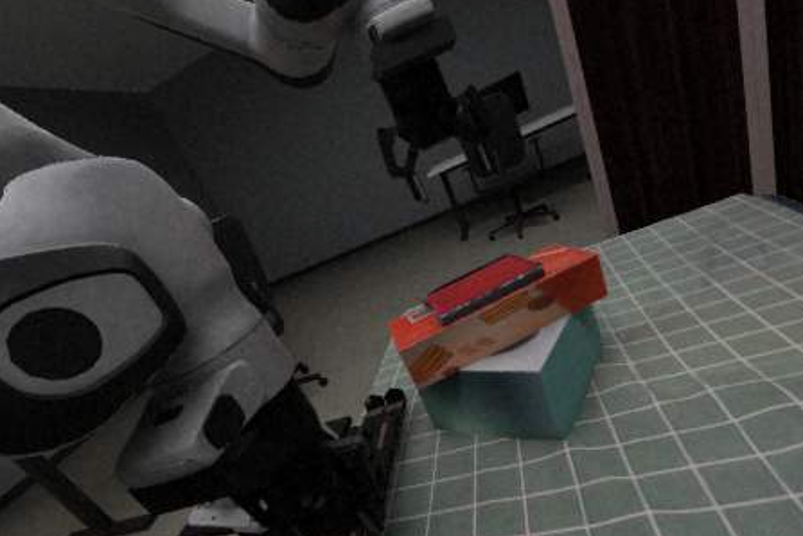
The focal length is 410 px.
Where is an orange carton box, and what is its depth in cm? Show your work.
Location: (570, 285)
Opposite edges: (402, 357), (599, 259)
Size in the image = √((599 - 402)² + (357 - 259)²) = 220 px
True size ≈ 22.5 cm
Depth = focal length × true size / size in the image = 410 × 22.5 / 220 = 41.9 cm
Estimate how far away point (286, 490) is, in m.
0.34
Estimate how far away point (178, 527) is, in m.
1.86
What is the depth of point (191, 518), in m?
0.54
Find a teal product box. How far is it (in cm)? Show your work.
Location: (547, 396)
Opposite edges: (504, 347), (549, 440)
Size in the image = √((549 - 504)² + (440 - 347)²) = 103 px
True size ≈ 10.3 cm
Depth = focal length × true size / size in the image = 410 × 10.3 / 103 = 41.0 cm
